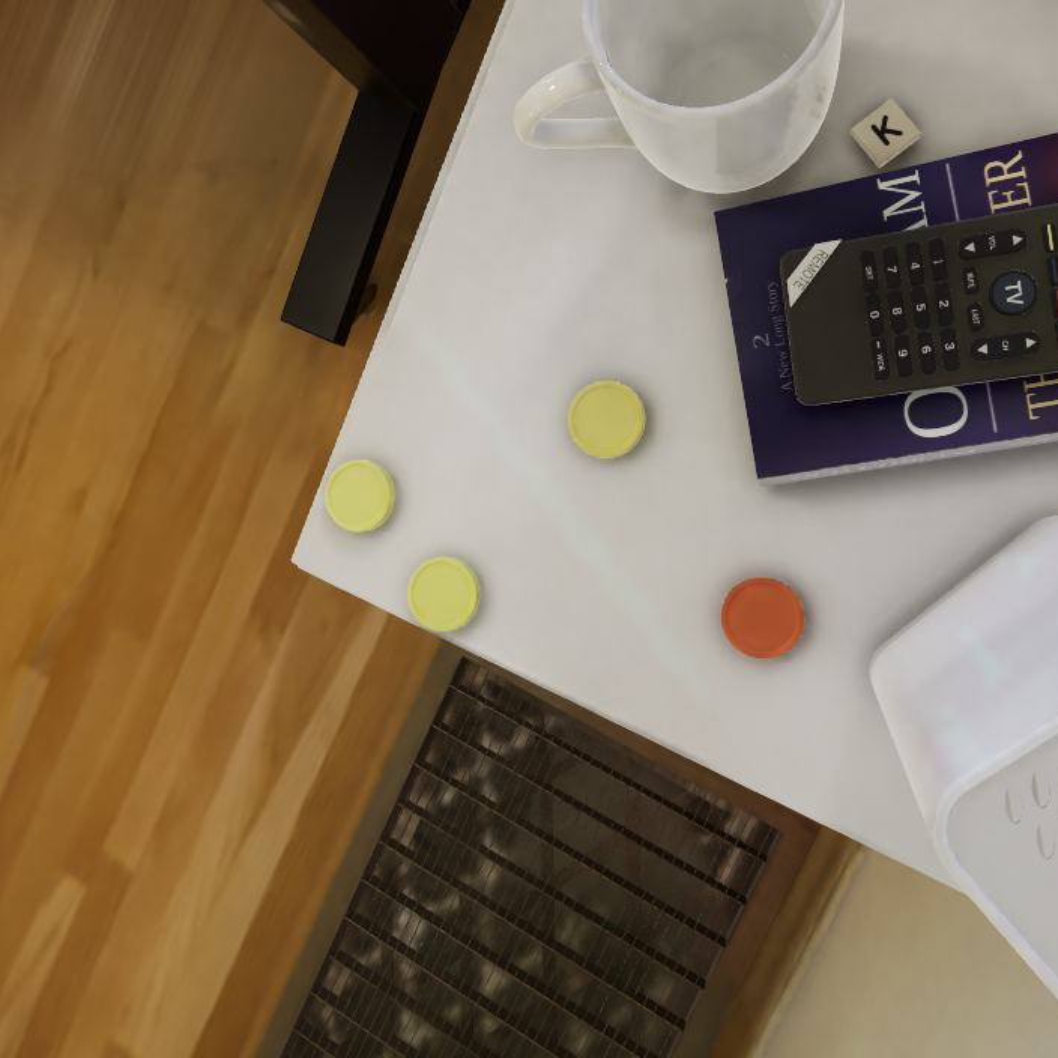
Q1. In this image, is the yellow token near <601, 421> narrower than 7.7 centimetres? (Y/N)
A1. Y

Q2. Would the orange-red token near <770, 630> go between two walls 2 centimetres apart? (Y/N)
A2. N

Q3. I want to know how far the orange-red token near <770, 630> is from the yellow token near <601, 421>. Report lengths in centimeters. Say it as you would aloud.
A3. eleven centimetres

